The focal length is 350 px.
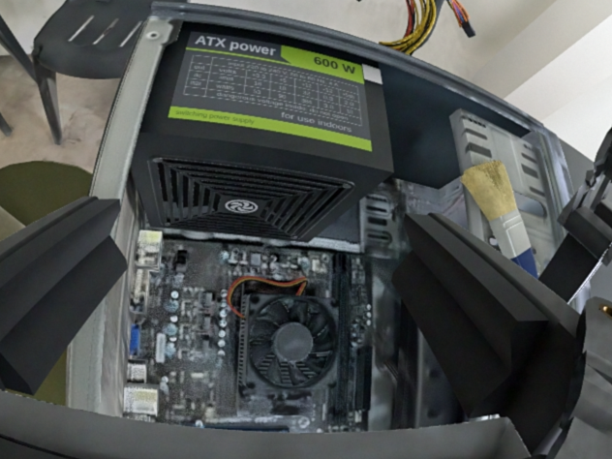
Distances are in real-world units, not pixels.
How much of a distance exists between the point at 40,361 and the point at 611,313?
0.323ft

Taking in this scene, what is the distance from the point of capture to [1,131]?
0.879 m

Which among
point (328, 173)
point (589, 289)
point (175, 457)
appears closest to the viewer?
point (175, 457)

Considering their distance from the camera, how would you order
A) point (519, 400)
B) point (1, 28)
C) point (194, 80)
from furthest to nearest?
point (1, 28), point (194, 80), point (519, 400)

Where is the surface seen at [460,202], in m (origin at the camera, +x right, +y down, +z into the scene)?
(0.176, -0.034, 0.369)

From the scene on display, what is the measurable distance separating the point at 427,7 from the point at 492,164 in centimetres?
13.5

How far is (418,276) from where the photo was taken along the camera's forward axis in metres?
0.089

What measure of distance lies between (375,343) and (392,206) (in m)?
0.148

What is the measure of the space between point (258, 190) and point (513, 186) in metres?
0.187

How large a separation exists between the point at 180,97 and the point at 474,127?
0.202 m

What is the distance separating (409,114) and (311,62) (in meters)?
0.115

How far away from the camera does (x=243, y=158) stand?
0.180 m

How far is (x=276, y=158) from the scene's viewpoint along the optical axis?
18.0 centimetres

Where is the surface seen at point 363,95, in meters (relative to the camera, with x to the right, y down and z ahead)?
(0.037, -0.084, 0.204)

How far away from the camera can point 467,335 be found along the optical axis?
6.3cm

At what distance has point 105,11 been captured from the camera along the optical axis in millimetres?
758

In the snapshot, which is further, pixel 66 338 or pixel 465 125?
pixel 465 125

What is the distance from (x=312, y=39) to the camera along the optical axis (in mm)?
193

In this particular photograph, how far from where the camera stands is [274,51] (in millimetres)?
193

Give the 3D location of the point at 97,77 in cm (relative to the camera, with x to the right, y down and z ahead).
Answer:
(-49.9, -39.4, 69.6)

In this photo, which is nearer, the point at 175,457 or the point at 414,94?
the point at 175,457

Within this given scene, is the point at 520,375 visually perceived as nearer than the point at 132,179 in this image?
Yes

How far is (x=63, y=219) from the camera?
68mm
